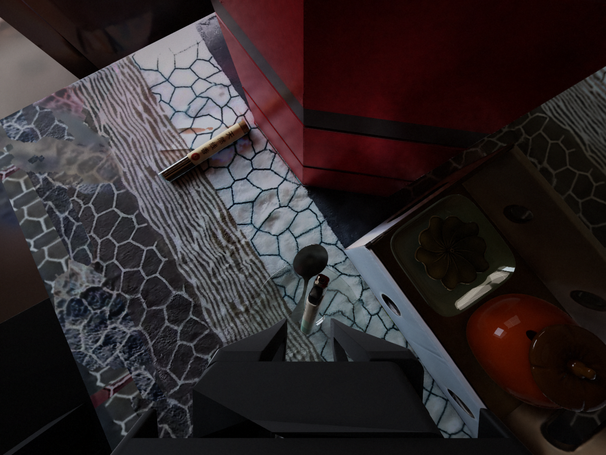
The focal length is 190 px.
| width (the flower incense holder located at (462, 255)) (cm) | 7 |
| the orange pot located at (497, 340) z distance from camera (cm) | 17 |
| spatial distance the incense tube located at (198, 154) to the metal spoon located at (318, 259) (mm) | 196 |
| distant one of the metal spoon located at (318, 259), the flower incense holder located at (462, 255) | flower incense holder |
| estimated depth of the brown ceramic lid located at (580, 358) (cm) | 15 |
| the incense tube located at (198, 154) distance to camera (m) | 0.22 |
